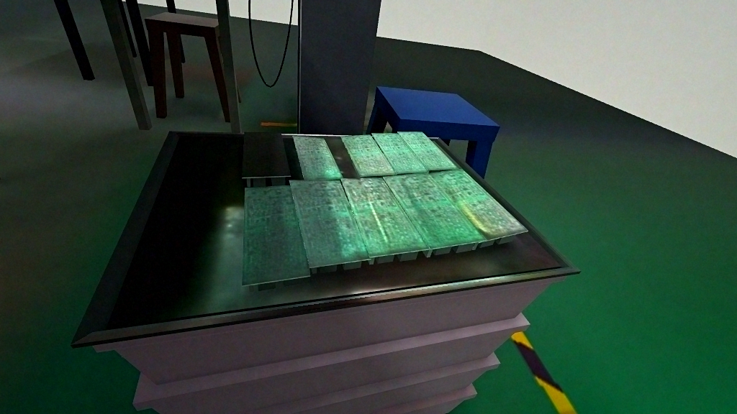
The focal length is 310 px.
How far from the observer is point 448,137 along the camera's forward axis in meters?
0.81

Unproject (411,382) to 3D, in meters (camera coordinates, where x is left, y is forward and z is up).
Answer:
(-0.064, 0.457, -0.260)

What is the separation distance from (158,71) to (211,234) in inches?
60.30

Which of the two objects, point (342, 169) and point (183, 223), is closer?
point (183, 223)

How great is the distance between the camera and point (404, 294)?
11.93 inches

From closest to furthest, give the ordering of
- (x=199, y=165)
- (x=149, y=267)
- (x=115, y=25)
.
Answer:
(x=149, y=267)
(x=199, y=165)
(x=115, y=25)

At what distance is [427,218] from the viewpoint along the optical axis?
0.38m

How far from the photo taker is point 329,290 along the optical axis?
29.7 centimetres

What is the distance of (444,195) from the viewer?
16.38 inches

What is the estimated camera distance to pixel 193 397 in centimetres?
31.7

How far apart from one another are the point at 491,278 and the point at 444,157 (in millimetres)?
251

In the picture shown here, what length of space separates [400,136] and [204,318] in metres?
0.45

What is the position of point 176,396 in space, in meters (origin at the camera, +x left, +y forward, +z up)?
(0.192, 0.308, -0.190)

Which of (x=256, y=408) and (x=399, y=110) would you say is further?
(x=399, y=110)

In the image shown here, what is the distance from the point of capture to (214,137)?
20.39 inches

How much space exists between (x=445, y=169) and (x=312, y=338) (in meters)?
0.32

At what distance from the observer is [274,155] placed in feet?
1.50
